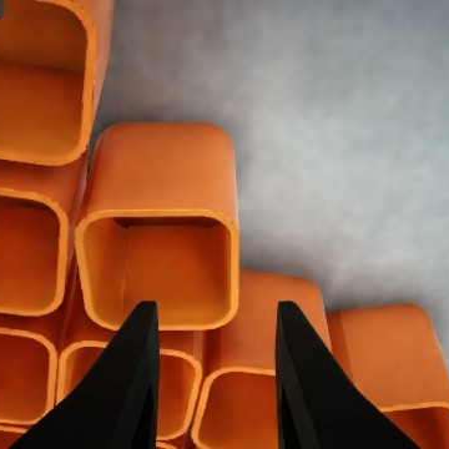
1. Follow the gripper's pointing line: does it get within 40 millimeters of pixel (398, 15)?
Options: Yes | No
No
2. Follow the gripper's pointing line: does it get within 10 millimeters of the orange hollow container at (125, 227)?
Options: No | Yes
No
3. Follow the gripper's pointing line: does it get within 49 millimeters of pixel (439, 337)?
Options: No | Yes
No
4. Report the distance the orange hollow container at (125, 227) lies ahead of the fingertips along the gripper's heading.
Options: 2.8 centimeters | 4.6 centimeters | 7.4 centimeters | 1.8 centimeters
4.6 centimeters
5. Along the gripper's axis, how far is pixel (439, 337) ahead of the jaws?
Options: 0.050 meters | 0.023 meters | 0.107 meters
0.050 meters
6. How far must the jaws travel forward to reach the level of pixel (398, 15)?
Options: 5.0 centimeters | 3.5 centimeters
5.0 centimeters
